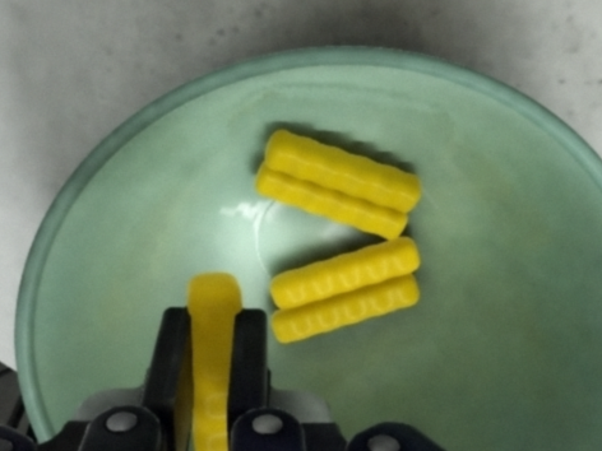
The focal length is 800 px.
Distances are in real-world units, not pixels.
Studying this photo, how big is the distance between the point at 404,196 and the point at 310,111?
0.136ft

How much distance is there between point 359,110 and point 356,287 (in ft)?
0.208

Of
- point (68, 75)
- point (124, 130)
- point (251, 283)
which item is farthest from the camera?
point (251, 283)

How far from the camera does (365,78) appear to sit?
8.74 inches

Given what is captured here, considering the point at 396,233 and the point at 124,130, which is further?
the point at 396,233

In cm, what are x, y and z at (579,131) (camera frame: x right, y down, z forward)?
(9.6, -3.3, 27.9)

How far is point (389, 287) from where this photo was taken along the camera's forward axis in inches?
10.93

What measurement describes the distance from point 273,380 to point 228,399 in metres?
0.152

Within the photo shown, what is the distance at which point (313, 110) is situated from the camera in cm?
25.3

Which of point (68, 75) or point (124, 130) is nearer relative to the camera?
point (124, 130)

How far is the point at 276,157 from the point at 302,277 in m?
0.049

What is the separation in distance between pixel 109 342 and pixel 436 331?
11.4 cm

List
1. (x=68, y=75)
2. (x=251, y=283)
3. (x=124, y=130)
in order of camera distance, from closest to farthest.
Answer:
(x=124, y=130) < (x=68, y=75) < (x=251, y=283)

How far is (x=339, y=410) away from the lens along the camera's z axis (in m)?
0.289

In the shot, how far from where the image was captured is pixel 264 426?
0.130 meters

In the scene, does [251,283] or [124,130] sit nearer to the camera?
[124,130]

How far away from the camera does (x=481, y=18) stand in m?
0.264

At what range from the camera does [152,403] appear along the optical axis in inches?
5.49

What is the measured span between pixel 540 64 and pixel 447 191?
53mm

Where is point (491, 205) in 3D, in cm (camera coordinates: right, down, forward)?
(6.1, -0.6, 26.0)

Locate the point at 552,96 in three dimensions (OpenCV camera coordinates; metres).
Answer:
(0.086, -0.044, 0.274)

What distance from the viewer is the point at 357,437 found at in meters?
0.128

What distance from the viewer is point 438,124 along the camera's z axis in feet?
0.803
